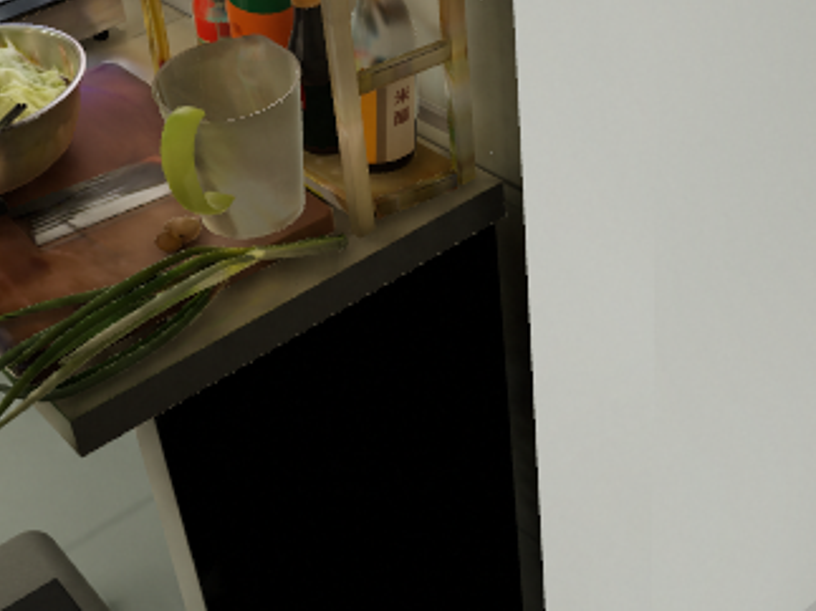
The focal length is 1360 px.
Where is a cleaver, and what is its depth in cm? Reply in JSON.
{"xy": [36, 223], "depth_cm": 140.6}
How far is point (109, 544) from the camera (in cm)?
212.7
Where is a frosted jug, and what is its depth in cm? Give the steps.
Pixel: (203, 150)
Edges: (220, 40), (247, 236)
Span in the image = sqrt((247 - 220)^2 + (236 - 40)^2) = 198 px
Physical span: about 19.6 cm
Distance = focal length * physical span / span in the image = 1360 * 19.6 / 198 = 134.6 cm
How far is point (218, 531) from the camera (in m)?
1.38
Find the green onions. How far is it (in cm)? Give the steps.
Pixel: (104, 326)
Edges: (76, 310), (115, 375)
Span in the image = sqrt((115 - 76)^2 + (375 - 310)^2) = 76 px
Physical span: about 6.9 cm
Distance = focal length * physical span / span in the image = 1360 * 6.9 / 76 = 123.5 cm
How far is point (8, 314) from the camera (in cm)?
127.3
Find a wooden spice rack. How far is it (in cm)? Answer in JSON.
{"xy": [428, 175], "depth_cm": 141.0}
